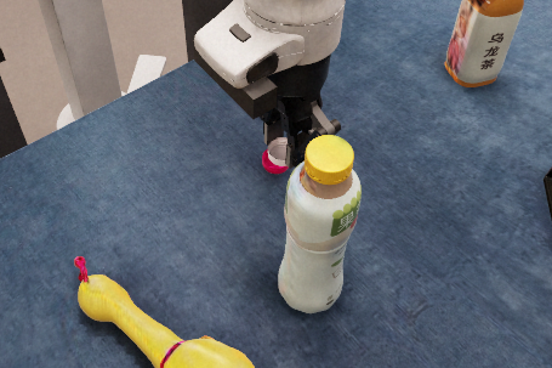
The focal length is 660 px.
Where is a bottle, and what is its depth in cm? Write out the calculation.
Position in the image: (468, 54)
Endpoints: (455, 23), (510, 41)
Span in the image = sqrt((510 - 455)**2 + (41 - 23)**2) = 58 px
True span ~ 7.1 cm
Depth = focal length * true span / span in the image = 660 * 7.1 / 58 = 80.8 cm
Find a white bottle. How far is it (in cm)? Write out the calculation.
Position in the image: (322, 249)
Endpoints: (286, 234), (346, 243)
Span in the image = sqrt((346 - 286)**2 + (243 - 234)**2) = 61 px
True span ~ 5.5 cm
Depth = focal length * true span / span in the image = 660 * 5.5 / 61 = 59.5 cm
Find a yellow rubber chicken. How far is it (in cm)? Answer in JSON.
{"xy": [154, 343], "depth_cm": 60.4}
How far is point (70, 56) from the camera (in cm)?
111.2
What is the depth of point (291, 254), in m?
0.612
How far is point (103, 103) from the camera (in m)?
1.230
